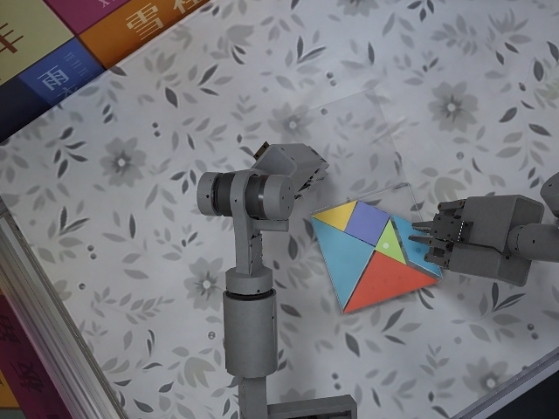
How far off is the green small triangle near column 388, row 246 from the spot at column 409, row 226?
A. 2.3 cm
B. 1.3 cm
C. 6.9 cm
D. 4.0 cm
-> D
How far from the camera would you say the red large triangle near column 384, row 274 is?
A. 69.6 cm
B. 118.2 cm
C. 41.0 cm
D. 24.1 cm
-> B
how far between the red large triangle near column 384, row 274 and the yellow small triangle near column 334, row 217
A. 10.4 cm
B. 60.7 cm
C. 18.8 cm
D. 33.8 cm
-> A
